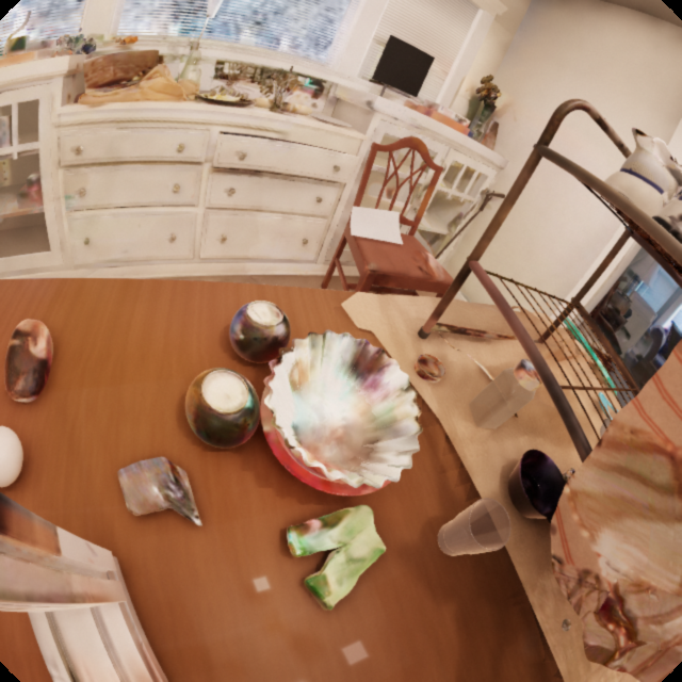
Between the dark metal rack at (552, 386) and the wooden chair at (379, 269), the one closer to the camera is the dark metal rack.
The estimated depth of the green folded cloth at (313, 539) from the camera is 9.0 in.
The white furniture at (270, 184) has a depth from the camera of 53.3 in.
